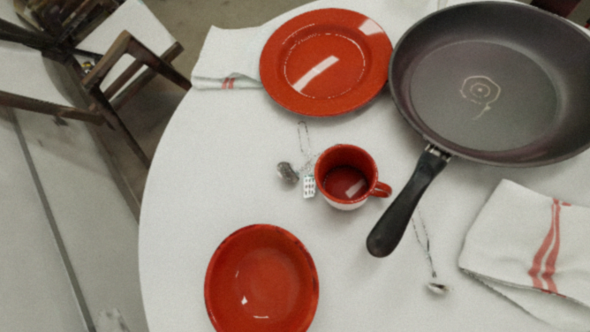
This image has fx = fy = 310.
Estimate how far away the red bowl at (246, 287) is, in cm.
44.6
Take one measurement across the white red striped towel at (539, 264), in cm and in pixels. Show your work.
Actual size ~ 15.7 cm
Edges: (525, 310), (560, 200)
Size in the image = sqrt((560 - 525)**2 + (310 - 200)**2) = 115 px
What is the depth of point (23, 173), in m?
0.869
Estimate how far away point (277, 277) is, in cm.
48.3
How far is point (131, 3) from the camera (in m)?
1.355
